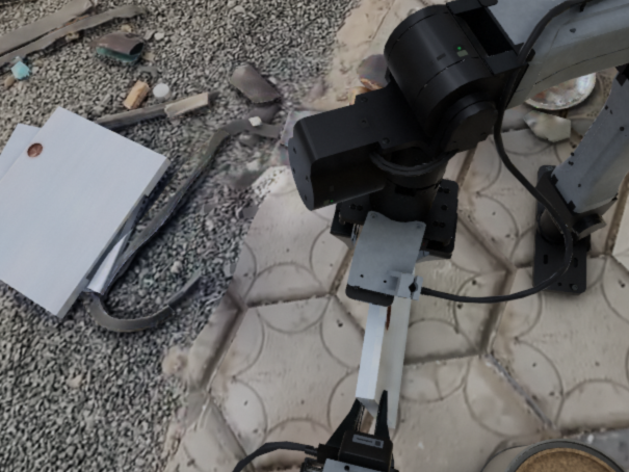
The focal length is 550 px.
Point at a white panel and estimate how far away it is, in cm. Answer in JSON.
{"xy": [68, 164], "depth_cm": 93.9}
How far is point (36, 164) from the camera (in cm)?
95.0
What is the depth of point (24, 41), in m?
1.09
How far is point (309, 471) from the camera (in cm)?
50.2
